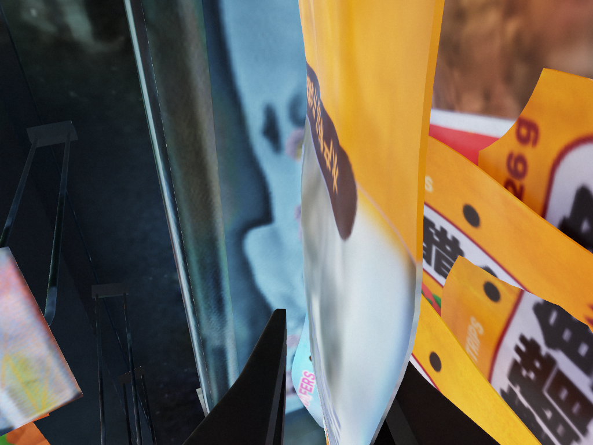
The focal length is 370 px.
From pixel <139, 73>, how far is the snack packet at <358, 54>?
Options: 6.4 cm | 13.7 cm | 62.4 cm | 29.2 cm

13.7 cm

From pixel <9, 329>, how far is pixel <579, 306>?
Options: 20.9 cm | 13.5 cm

20.9 cm

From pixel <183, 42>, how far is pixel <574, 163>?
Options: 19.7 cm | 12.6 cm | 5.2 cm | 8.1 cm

12.6 cm

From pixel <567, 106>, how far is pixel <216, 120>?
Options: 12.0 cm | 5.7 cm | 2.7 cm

12.0 cm

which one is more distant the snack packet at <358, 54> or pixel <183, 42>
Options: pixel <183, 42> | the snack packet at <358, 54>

pixel <183, 42>

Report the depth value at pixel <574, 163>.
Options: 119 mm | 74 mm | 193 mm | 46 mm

74 mm

